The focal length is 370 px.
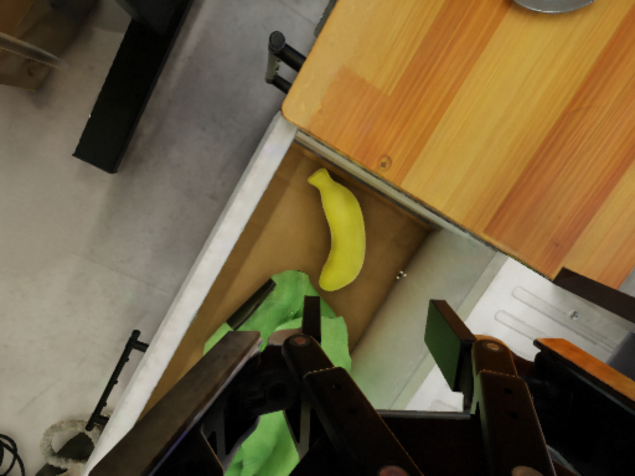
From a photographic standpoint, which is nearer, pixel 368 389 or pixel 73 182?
pixel 368 389

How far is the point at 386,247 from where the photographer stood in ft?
1.04

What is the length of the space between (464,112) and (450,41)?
0.118ft

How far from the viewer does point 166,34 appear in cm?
62.7

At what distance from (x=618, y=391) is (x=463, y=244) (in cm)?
18.2

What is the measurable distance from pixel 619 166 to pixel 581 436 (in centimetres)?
18.1

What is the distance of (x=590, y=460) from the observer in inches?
4.20

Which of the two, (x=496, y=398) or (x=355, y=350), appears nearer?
(x=496, y=398)

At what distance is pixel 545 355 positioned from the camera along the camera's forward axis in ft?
0.39

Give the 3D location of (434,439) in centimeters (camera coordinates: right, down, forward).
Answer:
(2.7, 4.7, 8.7)

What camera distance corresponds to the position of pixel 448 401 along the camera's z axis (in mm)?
248

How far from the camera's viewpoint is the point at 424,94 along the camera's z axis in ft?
0.64

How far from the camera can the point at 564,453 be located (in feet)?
0.37

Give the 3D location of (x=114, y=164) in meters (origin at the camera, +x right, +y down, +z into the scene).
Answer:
(-0.364, -0.132, 0.666)

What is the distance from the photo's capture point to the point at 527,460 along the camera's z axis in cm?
7.4

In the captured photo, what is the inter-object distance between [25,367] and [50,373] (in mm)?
48

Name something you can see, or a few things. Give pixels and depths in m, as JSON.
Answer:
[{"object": "yellow banana", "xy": [339, 208], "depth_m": 0.262}, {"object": "drawer", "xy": [134, 342], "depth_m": 0.625}]

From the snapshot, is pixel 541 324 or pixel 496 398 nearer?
pixel 496 398
